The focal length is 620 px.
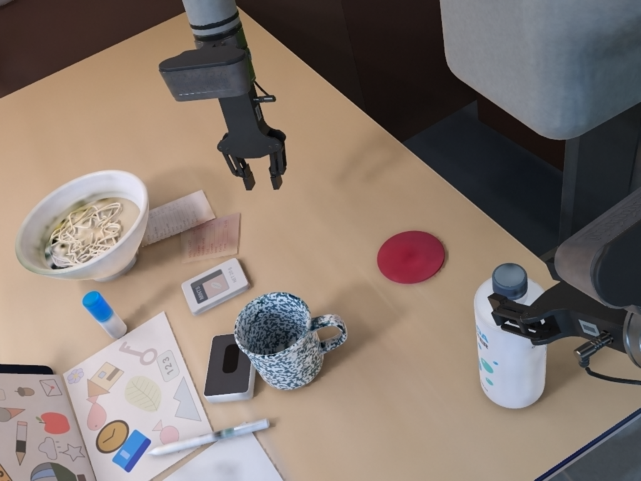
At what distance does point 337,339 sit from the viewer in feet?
2.439

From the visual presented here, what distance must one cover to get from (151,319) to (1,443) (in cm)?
24.2

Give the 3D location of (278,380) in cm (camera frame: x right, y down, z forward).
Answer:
(-4.9, 16.4, 72.6)

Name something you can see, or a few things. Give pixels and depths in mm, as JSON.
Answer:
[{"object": "flat illustrated sheet", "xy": [144, 373], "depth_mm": 816}, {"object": "pen", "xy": [232, 430], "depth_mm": 719}, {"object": "pink paper slip", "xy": [226, 235], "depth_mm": 953}]

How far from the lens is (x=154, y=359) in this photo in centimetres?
82.8

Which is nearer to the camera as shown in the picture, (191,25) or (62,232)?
(191,25)

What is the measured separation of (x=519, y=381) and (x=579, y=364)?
223mm

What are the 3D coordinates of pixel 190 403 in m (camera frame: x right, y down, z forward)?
(-0.161, 0.201, 0.770)

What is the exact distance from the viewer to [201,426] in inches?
29.29

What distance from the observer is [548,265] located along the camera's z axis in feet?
1.757

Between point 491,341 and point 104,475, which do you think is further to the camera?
point 104,475

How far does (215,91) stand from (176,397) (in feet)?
1.251

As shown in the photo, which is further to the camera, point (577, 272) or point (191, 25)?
point (191, 25)

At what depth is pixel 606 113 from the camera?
0.590 m

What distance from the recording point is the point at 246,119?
778mm

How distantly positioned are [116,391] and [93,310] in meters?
0.109

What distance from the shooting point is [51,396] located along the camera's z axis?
80.8 cm

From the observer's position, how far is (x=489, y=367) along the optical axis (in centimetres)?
62.5
